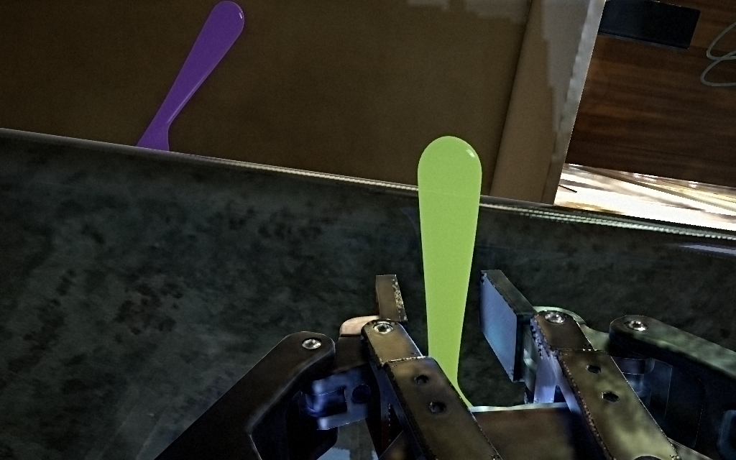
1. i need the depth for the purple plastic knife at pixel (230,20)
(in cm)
Around 30.8 cm.
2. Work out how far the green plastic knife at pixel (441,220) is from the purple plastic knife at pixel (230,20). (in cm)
Around 22.7 cm.
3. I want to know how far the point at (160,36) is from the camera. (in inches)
Around 12.4 in.
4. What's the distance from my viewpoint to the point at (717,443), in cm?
Around 10.4 cm.
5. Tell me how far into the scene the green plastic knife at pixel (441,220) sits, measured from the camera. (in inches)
Around 6.4 in.
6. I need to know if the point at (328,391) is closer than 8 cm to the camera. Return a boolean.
False
